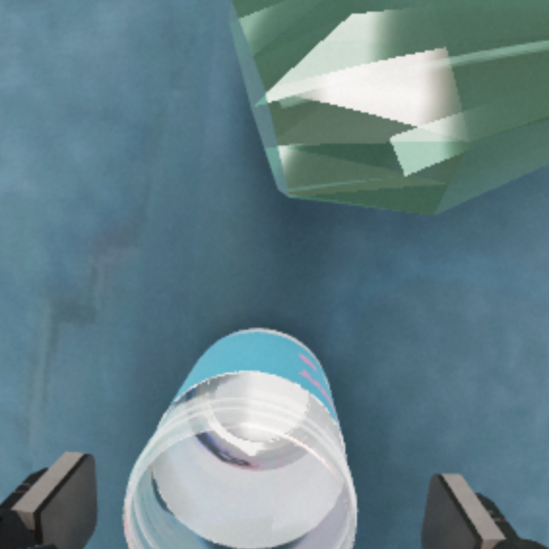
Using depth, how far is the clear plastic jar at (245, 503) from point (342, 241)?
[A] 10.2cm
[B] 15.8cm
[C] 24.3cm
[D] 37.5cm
A

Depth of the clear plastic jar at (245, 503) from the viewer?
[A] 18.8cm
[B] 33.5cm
A

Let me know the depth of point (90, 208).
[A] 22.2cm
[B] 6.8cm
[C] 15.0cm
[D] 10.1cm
A

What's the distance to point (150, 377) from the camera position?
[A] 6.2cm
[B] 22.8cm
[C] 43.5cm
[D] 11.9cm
B

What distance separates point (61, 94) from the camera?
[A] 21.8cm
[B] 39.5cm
A

